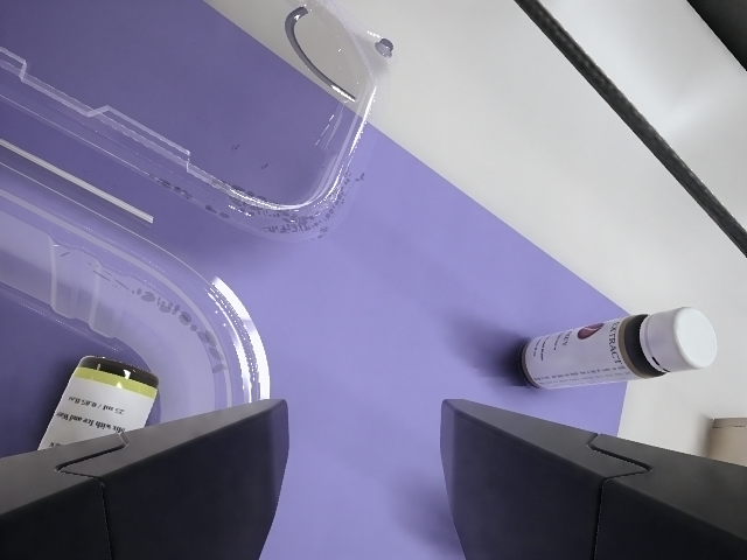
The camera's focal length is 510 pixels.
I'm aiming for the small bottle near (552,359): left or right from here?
Right.
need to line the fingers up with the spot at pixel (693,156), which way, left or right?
Right.
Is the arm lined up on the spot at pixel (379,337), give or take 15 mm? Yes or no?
No.
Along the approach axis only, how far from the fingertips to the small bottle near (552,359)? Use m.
0.115 m.
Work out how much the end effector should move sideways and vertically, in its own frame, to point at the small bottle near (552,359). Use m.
0.077 m to the right, 0.036 m down.
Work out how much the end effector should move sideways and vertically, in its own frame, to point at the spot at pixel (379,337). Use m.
0.004 m to the right, 0.025 m down.
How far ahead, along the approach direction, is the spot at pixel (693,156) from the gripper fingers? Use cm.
27.4 cm.
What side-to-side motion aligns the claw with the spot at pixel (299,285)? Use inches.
1.1 in to the left.
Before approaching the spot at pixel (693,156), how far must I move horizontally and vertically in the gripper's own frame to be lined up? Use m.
0.222 m to the right, 0.049 m up.
